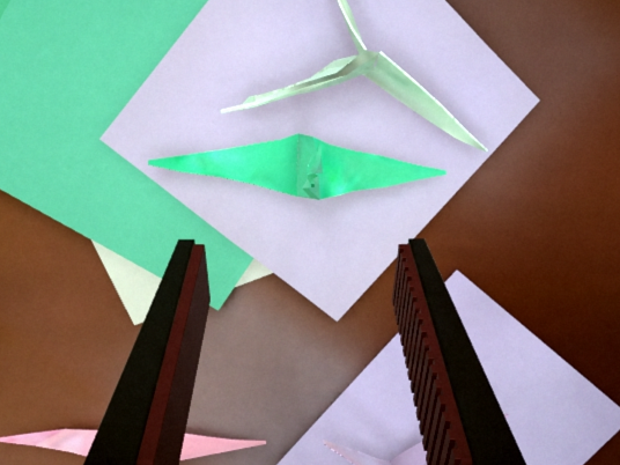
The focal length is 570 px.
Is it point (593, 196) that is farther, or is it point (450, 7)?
point (593, 196)

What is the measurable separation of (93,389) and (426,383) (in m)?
0.216

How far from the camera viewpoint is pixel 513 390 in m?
0.317

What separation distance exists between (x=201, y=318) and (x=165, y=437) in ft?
0.150

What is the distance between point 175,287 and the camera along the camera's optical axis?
0.142m

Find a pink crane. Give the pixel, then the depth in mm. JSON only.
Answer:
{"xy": [82, 443], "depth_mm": 293}

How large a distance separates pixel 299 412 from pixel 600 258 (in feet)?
0.590

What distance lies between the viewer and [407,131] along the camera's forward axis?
26.7 centimetres

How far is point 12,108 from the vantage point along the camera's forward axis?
0.797ft

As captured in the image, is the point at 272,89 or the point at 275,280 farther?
the point at 275,280

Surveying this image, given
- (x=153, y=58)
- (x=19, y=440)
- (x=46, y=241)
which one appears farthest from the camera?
(x=19, y=440)

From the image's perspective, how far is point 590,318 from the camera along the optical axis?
313 mm

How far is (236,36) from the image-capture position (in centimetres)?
24.4

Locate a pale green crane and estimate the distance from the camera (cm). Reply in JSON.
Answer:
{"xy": [348, 67], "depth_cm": 23.2}

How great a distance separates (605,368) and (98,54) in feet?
1.015

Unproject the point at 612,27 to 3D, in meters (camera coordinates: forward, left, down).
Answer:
(0.269, -0.143, -0.097)

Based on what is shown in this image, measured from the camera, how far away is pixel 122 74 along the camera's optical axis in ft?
0.802

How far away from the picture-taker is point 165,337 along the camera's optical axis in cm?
12.8

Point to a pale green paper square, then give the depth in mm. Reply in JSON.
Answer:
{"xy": [131, 277], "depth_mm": 274}

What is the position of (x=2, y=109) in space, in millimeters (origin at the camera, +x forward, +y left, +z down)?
(243, 134, -54)
